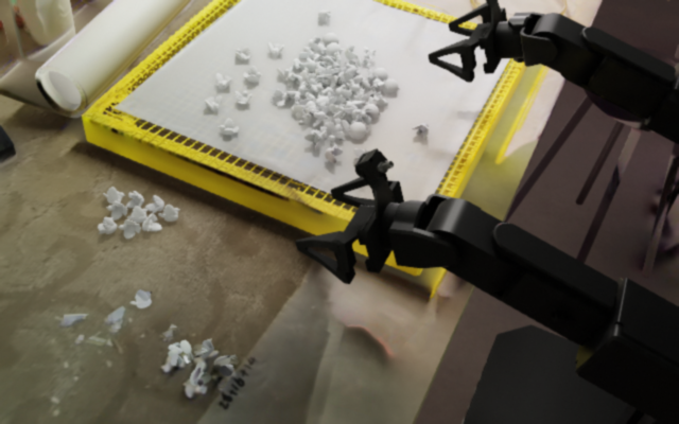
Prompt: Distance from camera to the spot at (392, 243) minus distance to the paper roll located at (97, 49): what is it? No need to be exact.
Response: -44 cm

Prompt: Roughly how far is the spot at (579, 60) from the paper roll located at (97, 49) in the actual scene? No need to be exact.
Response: 79 cm

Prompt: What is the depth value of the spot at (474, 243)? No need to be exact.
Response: 83 cm

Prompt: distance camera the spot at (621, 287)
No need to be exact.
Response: 84 cm

